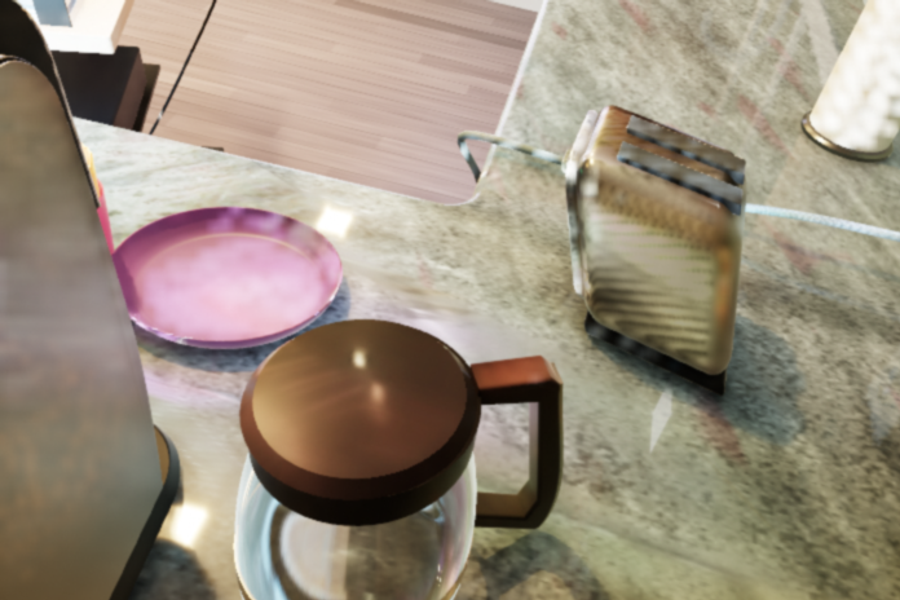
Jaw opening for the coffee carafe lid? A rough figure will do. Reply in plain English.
Somewhere near 12 cm.

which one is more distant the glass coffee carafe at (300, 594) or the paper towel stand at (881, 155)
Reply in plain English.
The paper towel stand sits farther back.

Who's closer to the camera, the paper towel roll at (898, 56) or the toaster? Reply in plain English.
The toaster is the nearer one.

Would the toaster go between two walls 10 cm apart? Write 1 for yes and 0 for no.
0

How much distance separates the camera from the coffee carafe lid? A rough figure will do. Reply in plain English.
It's roughly 38 cm from the lens.

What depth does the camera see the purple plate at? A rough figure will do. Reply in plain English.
That's 69 cm.

